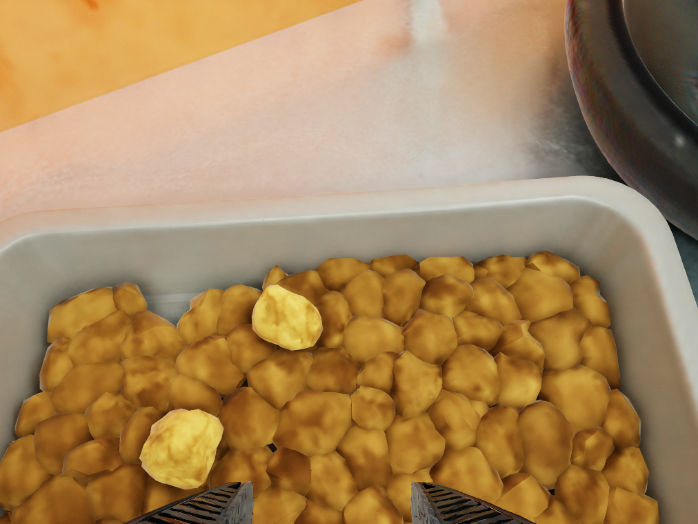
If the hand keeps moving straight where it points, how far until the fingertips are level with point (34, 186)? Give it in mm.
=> 182 mm.
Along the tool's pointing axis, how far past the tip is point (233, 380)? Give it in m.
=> 0.097 m.
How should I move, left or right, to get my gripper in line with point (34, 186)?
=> Left.
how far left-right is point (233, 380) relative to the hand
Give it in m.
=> Left 0.045 m.
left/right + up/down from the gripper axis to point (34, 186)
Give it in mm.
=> Left 170 mm; up 83 mm.
